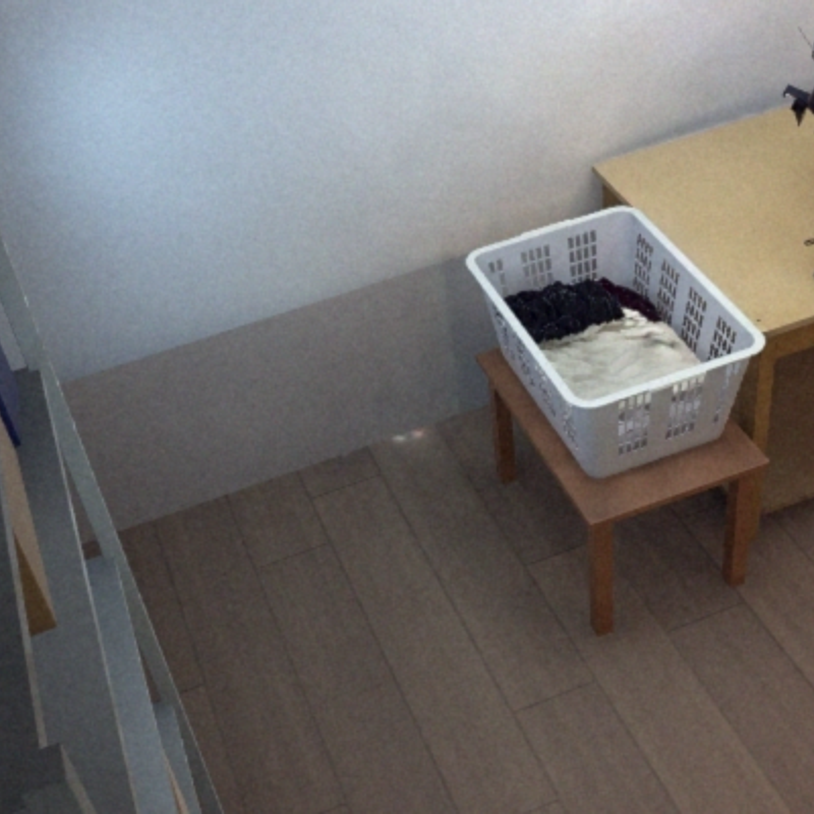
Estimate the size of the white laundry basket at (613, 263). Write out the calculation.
Real span ≈ 49.4 cm
Opposite edges: (517, 376), (722, 294)
Apparent span = √((722 - 517)² + (376 - 294)²) = 221 px
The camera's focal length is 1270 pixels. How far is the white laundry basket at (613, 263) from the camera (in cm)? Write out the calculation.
Depth = focal length · real span / apparent span = 1270 · 49.4 / 221 = 283.9 cm
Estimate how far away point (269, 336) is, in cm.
317.0
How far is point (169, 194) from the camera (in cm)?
284.3
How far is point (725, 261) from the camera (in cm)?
281.2
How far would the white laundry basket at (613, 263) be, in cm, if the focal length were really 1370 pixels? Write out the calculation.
Depth = focal length · real span / apparent span = 1370 · 49.4 / 221 = 306.2 cm
